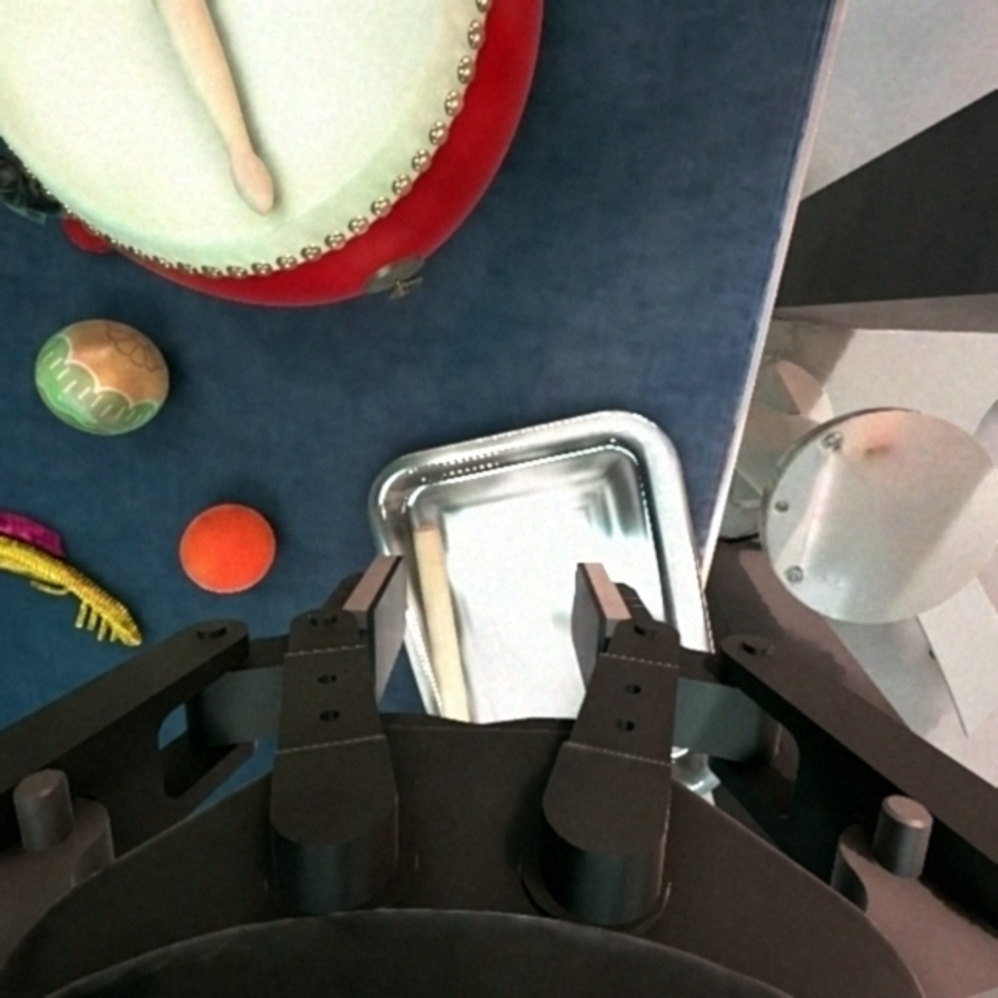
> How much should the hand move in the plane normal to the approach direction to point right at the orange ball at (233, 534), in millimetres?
156 to the left, 45 down
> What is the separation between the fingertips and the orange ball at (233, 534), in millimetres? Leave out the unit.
259
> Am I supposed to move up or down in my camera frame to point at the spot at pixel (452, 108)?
up
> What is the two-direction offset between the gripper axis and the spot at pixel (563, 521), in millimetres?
40 to the right, 42 down
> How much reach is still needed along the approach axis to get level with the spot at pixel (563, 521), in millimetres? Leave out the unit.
217
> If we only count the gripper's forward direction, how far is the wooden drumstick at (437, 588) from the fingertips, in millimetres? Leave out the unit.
210
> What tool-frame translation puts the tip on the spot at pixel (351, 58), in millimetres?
49 to the left, 159 up, 97 forward
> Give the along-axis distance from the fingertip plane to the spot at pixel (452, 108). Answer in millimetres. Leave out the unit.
107
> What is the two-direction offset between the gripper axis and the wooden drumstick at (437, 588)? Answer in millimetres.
38 to the left, 83 down
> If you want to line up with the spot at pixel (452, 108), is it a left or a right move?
left
